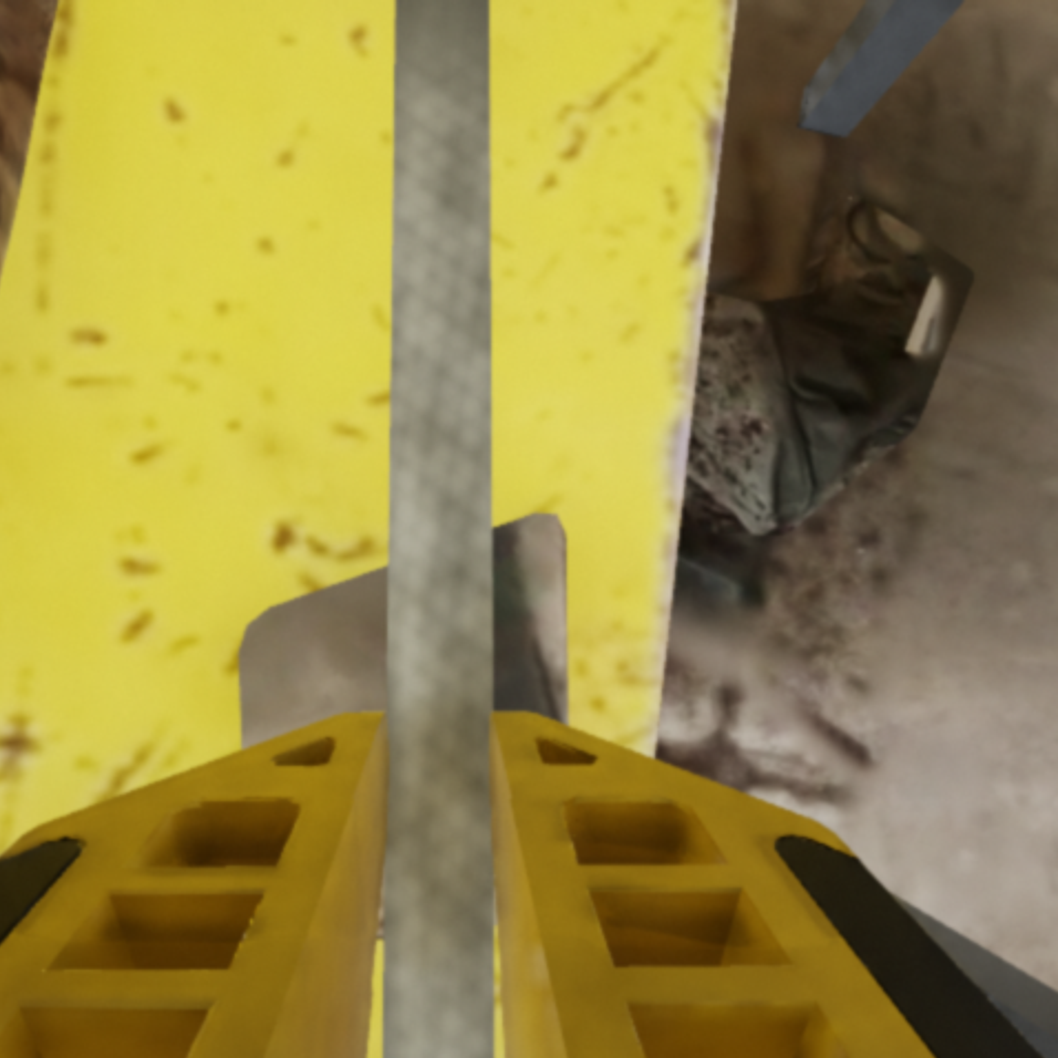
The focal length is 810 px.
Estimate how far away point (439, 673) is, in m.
0.096
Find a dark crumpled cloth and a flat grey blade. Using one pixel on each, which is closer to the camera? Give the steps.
Dark crumpled cloth: at (806, 368), depth ≈ 67.1 cm
Flat grey blade: at (445, 330), depth ≈ 10.2 cm
Compare the depths: 10.2 < 67.1
Answer: flat grey blade
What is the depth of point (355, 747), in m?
0.080
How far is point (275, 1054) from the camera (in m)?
0.045
